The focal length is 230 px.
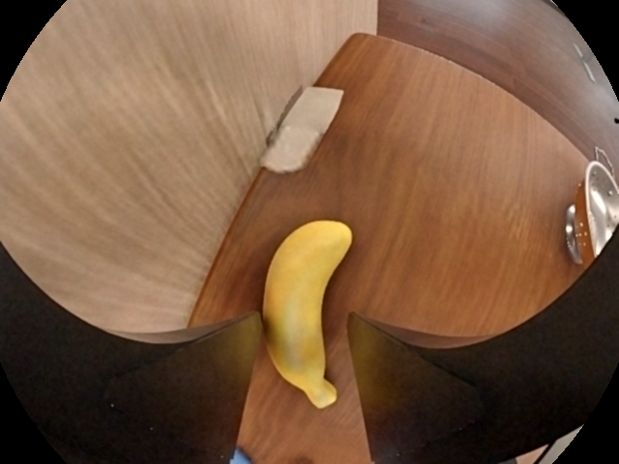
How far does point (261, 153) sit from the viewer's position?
14.4 centimetres

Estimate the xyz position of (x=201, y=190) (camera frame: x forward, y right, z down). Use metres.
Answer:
(0.108, -0.055, -0.021)

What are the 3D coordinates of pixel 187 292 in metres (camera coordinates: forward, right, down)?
(0.131, -0.079, 0.039)

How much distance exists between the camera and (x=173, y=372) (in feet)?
0.11

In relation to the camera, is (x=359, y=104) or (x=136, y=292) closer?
(x=136, y=292)

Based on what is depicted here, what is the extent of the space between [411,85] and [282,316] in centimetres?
17.4

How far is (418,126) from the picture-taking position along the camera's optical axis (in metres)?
0.13

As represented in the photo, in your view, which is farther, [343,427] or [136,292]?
[343,427]

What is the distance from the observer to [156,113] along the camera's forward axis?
0.06 meters

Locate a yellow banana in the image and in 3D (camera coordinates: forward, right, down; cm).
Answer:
(308, 263), at (10.0, -0.1, 1.4)

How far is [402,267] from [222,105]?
0.12 m

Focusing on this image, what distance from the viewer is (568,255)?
9.6 centimetres

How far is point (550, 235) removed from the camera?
0.10 metres

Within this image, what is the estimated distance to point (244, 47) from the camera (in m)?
0.08

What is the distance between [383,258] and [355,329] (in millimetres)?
48

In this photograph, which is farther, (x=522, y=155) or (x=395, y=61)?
(x=395, y=61)

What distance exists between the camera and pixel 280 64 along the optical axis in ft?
0.36

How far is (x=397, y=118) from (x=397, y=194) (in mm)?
55
